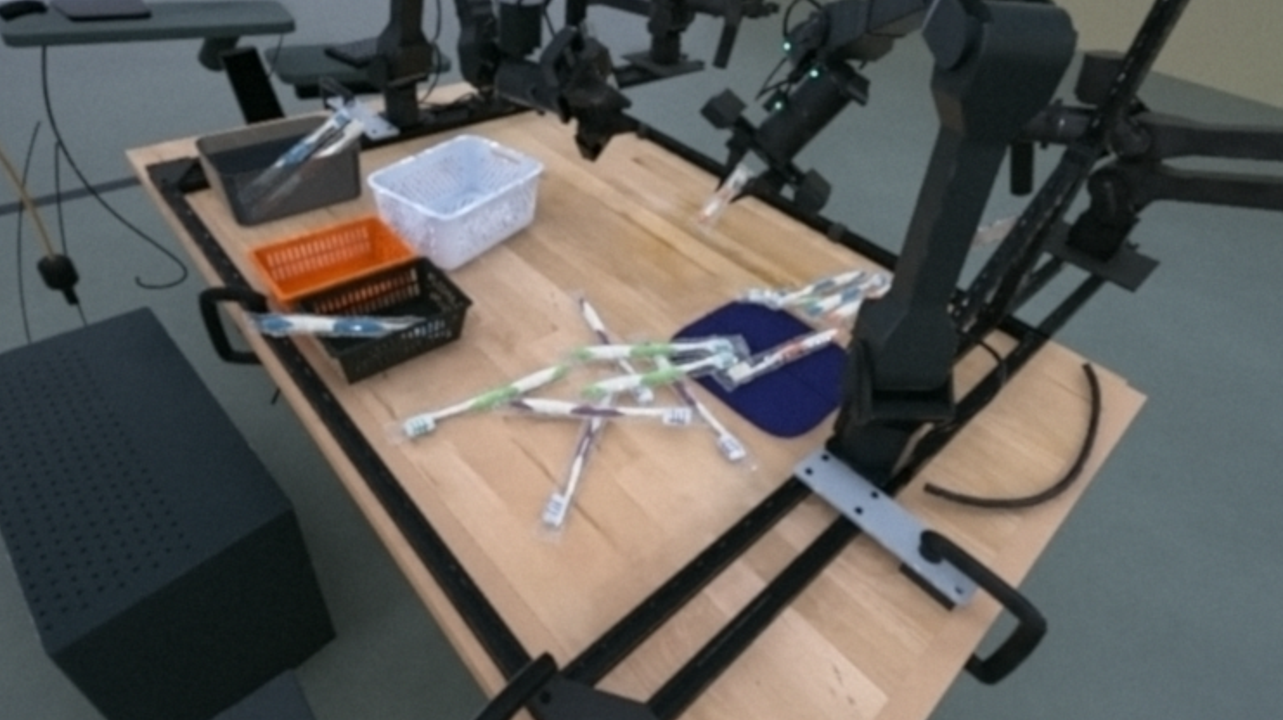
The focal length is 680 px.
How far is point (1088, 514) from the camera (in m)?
1.604
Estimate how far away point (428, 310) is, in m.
0.804
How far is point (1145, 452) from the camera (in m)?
1.783
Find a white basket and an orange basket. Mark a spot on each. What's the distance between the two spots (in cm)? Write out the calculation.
White basket: pixel (438, 229), depth ≈ 82.7 cm
Orange basket: pixel (366, 262), depth ≈ 86.7 cm
Offset in the image plane ≈ 11.0 cm
Depth offset = 86.7 − 82.7 = 4.0 cm
Total distance = √(offset in the image plane² + depth offset²) = √(11.0² + 4.0²) = 11.7 cm
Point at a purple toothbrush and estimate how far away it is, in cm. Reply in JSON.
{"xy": [580, 452], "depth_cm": 64.0}
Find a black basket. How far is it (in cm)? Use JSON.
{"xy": [366, 364], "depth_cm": 69.2}
